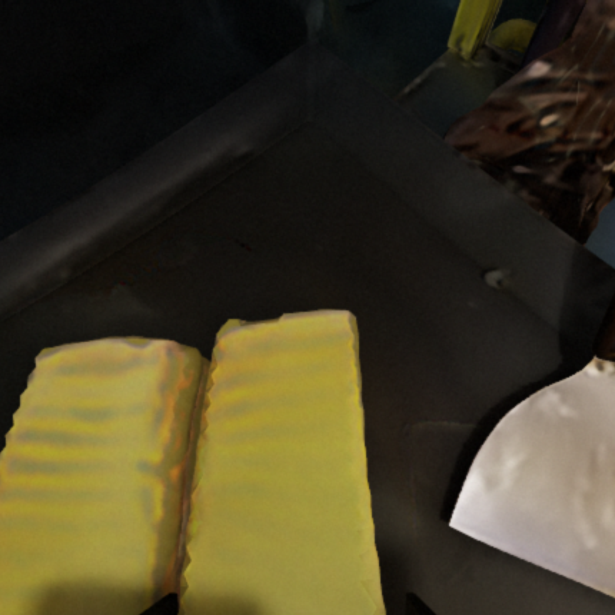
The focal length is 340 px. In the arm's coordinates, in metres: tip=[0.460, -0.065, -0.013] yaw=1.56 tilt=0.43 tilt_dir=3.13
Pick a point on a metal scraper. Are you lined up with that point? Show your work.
Metal scraper: pixel (528, 491)
Going straight down, the gripper lands at: (293, 600)
Error right in the picture ≈ 0.103 m
Error up in the picture ≈ 0.037 m
Picture right, in the arm's axes = (cos(yaw), sin(yaw)) = (cos(1.56), sin(1.56)) = (0.011, 1.000)
Picture up, in the arm's axes = (-sin(yaw), cos(yaw)) = (-1.000, 0.011)
Move = error right × picture right + error up × picture up = 0.103 × (0.011, 1.000) + 0.037 × (-1.000, 0.011) = (-0.036, 0.103) m
New position = tip + move = (0.460, -0.065) + (-0.036, 0.103) = (0.424, 0.038) m
Length of the move = √((-0.036)² + 0.103²) = 0.109 m
Lined up (within 0.02 m)? 0.109 ≥ 0.02, so no
